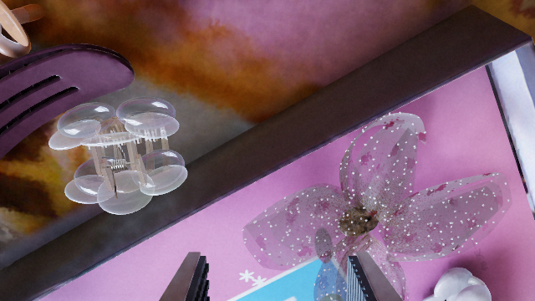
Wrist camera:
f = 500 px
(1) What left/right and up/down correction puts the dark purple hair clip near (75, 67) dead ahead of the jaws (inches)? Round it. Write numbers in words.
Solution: three inches to the left, then three inches up
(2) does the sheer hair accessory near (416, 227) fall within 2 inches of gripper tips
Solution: no
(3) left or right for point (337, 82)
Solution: right
